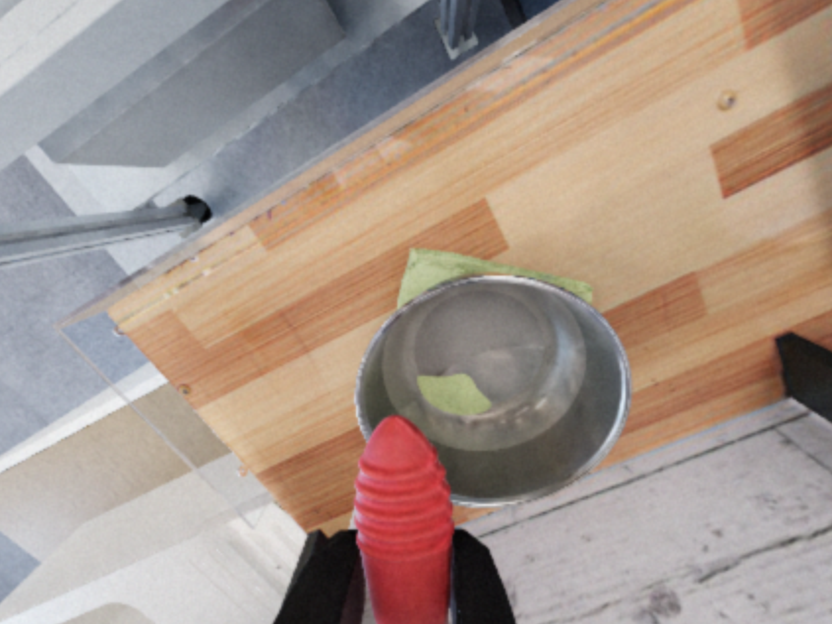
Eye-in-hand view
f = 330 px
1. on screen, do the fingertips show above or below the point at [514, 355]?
below
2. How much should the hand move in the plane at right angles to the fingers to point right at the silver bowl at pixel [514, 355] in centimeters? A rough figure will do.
5 cm to the right; 0 cm up
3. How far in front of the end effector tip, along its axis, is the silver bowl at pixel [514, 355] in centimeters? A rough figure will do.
11 cm
